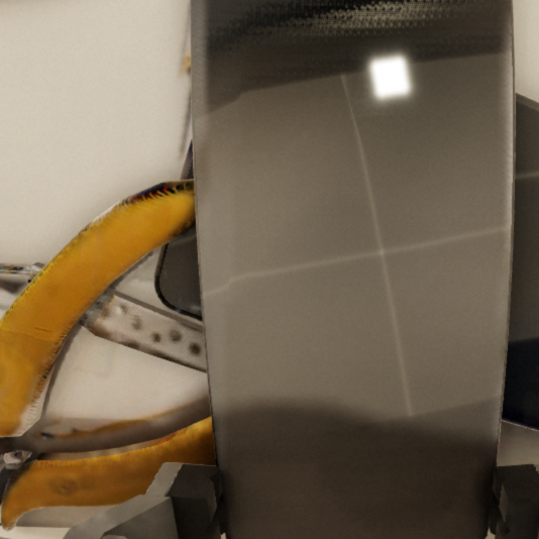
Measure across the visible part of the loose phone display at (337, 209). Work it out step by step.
Actual span ≈ 6.5 cm
Opposite edges: (195, 212), (514, 206)
Span in pixels = √((514 − 195)² + (212 − 206)²) = 319 px
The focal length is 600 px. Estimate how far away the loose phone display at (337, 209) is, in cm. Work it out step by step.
Distance from the camera = focal length × actual span ÷ span in pixels = 600 × 6.5 ÷ 319 = 12.2 cm
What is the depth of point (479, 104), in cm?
11.5
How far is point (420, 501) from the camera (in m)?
0.14
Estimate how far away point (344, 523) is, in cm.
13.8
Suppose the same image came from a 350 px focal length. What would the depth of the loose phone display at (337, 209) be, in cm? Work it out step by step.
Distance from the camera = focal length × actual span ÷ span in pixels = 350 × 6.5 ÷ 319 = 7.1 cm
